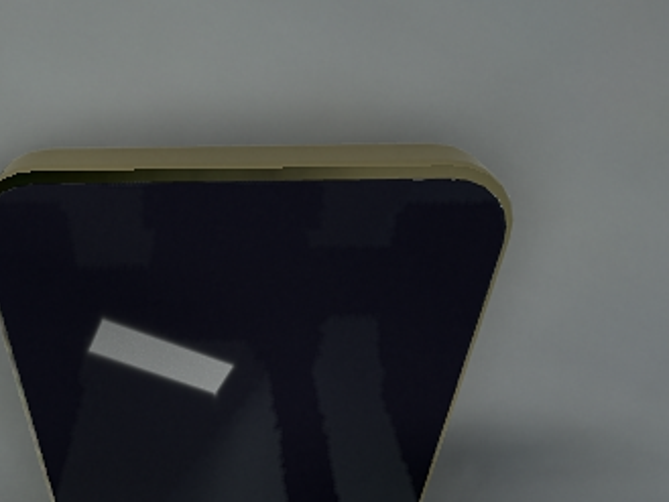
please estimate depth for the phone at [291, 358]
0.087 m.
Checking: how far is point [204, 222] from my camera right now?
0.072 m.
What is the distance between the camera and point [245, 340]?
0.083 m.
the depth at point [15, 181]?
0.065 m.
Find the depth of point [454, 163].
0.076 m.
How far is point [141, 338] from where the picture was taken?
0.080 m.
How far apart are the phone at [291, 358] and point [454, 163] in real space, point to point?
0.037 m.
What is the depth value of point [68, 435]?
0.088 m.
